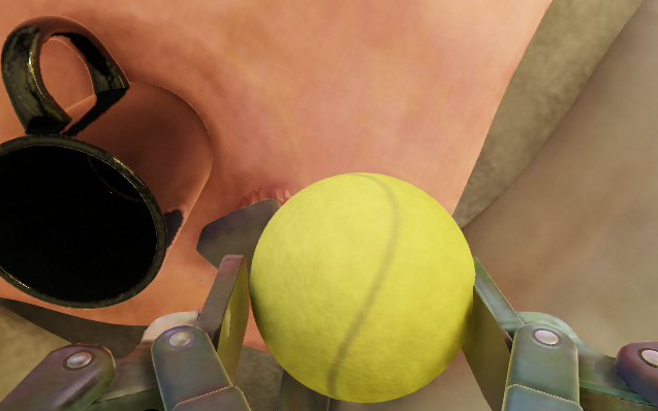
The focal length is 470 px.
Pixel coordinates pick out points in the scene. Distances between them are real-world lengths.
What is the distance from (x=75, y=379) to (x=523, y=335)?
0.291 feet

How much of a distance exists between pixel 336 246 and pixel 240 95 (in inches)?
7.00

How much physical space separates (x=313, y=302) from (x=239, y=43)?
183 mm

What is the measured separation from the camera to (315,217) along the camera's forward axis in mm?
118

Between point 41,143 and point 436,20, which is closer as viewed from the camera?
point 41,143

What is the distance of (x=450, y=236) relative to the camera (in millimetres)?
121

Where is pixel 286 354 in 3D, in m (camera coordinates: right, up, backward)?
(-0.011, -0.037, -0.119)

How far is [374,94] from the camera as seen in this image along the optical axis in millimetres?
252

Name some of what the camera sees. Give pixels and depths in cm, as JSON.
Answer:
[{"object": "tennis ball", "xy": [333, 317], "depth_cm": 10.9}]

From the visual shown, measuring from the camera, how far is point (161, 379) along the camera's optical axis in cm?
8.8

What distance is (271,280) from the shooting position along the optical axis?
0.12 m

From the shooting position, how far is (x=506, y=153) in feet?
1.26

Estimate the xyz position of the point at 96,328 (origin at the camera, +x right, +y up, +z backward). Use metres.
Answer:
(-0.235, -0.125, -0.473)

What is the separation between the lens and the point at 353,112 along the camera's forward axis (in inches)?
10.03

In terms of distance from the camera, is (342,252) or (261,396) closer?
(342,252)

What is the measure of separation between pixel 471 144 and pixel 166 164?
0.17 meters

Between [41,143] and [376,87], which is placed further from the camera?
[376,87]

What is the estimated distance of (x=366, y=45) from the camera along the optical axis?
24.2cm
